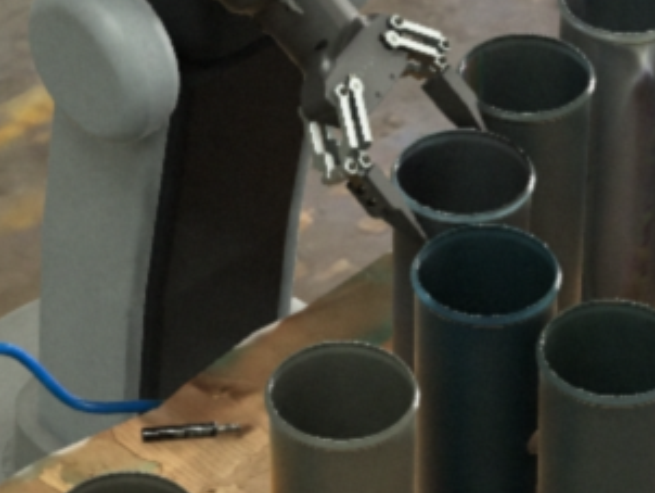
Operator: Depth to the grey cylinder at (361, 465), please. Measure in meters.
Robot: 1.84 metres
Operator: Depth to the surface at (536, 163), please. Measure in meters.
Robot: 2.08 metres
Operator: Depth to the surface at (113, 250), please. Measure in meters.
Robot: 2.72 metres
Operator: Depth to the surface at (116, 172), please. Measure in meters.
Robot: 2.66 metres
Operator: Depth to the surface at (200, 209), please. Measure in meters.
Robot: 2.71 metres
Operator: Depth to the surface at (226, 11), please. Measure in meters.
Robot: 2.56 metres
